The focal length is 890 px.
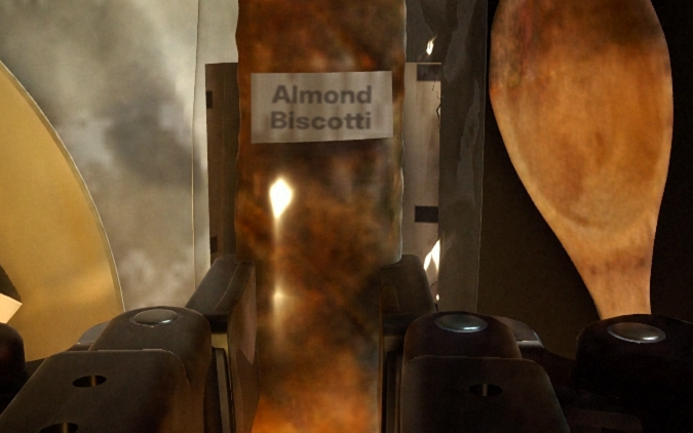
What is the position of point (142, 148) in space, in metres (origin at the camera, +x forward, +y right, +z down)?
(0.212, -0.049, -0.016)

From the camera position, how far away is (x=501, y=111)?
23.0 cm

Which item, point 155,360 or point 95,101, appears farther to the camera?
point 95,101

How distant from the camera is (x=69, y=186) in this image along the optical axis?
0.168 metres

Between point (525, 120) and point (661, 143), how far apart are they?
37 millimetres

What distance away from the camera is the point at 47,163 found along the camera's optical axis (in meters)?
0.173

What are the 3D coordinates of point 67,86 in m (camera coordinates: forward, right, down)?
(0.207, -0.065, -0.030)

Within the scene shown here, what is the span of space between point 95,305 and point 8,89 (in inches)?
1.83

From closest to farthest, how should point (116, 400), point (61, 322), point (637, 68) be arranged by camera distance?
point (116, 400) → point (61, 322) → point (637, 68)

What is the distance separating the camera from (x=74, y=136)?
0.210m

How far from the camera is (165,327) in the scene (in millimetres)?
94

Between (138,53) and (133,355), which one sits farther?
(138,53)

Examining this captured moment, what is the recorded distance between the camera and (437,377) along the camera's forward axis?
0.238 ft

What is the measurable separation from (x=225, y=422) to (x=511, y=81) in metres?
0.149

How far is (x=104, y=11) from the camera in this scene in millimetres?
205

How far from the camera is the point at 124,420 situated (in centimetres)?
6.0

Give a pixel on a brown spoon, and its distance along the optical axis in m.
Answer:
(593, 120), 0.239 m
